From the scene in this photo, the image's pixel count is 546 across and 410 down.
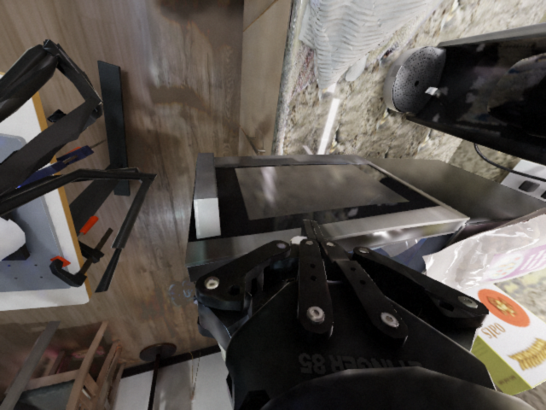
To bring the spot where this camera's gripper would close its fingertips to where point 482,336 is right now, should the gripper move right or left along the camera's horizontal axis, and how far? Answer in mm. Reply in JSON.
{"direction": "right", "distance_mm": 301}

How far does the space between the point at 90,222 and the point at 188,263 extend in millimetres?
747

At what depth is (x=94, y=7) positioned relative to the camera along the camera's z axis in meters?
0.800

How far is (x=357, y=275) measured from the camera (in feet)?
0.292

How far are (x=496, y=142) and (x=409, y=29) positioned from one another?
0.271 metres

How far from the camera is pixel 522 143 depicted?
0.300 metres

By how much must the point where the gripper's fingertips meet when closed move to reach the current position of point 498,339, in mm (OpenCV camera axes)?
(323, 188, 134)

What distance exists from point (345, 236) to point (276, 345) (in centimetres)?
17.4

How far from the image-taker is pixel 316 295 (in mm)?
75

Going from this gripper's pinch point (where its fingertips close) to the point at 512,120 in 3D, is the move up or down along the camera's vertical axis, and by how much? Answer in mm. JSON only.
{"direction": "up", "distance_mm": 144}

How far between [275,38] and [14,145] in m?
0.615

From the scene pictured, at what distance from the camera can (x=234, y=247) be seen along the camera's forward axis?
7.53 inches

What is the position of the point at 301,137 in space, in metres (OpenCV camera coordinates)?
(0.066, -0.156, 0.447)

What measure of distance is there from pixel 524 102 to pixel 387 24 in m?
0.206

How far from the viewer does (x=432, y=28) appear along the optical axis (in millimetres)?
397

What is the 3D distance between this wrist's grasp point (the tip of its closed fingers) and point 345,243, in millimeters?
84

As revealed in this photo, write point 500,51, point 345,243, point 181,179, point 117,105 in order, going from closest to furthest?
1. point 345,243
2. point 500,51
3. point 117,105
4. point 181,179

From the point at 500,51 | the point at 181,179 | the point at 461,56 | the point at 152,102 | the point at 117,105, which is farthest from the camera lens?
the point at 181,179

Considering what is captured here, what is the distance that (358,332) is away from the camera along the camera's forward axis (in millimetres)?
69

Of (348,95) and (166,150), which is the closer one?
(348,95)

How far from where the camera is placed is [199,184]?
0.225 meters

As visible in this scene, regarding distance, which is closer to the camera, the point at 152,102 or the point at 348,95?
the point at 348,95

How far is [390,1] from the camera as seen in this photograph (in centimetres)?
24.5

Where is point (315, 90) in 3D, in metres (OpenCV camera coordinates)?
(0.087, -0.236, 0.399)

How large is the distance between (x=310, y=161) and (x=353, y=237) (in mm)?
225

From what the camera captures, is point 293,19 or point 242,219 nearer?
point 242,219

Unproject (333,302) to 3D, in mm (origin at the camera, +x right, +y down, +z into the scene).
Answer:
(26, 41, 81)
